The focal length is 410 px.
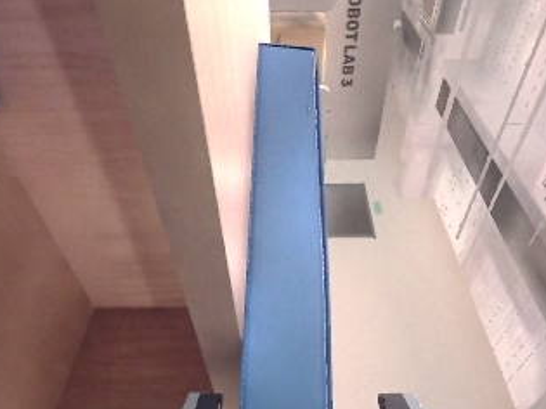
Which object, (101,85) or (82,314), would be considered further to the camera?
(82,314)

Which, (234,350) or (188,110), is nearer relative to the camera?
(188,110)

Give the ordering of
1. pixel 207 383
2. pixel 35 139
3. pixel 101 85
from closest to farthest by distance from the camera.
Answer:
pixel 101 85, pixel 35 139, pixel 207 383

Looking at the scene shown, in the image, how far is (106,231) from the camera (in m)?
0.75

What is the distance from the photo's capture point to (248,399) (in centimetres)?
16.7

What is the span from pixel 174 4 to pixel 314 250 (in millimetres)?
140

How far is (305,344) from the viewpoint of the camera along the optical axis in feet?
0.58

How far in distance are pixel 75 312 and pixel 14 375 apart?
18.6 centimetres

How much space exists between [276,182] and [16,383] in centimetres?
68.1

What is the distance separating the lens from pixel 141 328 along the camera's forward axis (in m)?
0.90

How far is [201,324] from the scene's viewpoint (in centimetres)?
16.8

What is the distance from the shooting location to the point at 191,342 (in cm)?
87.9

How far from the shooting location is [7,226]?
0.64 m

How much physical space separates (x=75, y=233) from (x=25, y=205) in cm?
10.3

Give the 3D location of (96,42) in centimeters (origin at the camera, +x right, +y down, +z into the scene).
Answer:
(-21.7, -20.0, 48.7)

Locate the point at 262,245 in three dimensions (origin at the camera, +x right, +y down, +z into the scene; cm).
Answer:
(-0.5, 1.9, 19.8)

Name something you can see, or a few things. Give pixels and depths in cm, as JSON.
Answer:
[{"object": "blue folder", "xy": [286, 146], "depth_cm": 22.7}]

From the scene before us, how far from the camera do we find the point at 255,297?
0.19 m
